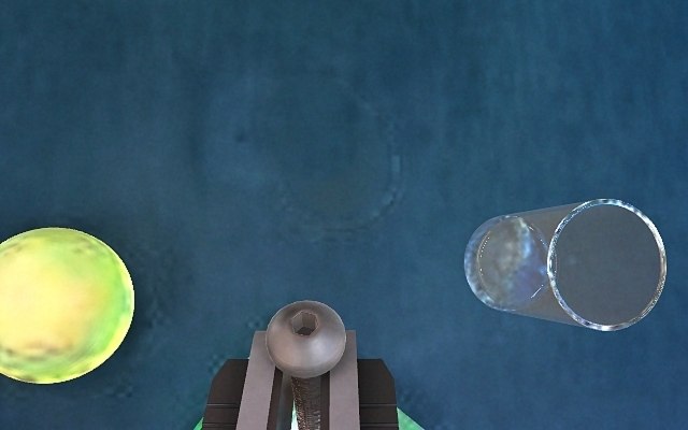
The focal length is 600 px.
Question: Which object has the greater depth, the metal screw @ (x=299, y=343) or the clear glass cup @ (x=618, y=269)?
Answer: clear glass cup

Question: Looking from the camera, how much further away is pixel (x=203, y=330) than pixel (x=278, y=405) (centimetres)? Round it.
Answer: 21

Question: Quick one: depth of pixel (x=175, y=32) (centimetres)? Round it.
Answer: 32

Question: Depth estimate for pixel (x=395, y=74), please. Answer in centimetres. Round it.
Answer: 34

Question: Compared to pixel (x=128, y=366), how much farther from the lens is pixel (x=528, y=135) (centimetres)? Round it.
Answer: 5

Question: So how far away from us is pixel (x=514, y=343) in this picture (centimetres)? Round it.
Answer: 34

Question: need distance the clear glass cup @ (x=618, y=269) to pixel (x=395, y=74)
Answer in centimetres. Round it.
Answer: 15

